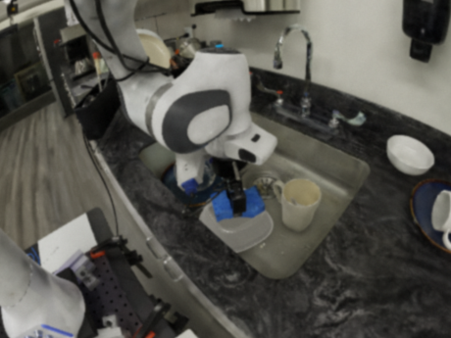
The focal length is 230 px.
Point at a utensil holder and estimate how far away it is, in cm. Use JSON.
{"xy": [104, 108], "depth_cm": 62.7}
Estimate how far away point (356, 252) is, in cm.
33.9
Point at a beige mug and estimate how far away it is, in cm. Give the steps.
Pixel: (295, 189)
Edge pixels: (296, 178), (301, 231)
Apparent size = √((301 - 296)² + (231 - 178)²) = 53 px
Physical size ≈ 13.3 cm
Depth = focal length · physical size / apparent size = 230 · 13.3 / 53 = 57.7 cm
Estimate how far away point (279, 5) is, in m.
0.516
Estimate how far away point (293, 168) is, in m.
0.725
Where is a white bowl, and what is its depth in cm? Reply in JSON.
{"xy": [402, 152], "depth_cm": 52.7}
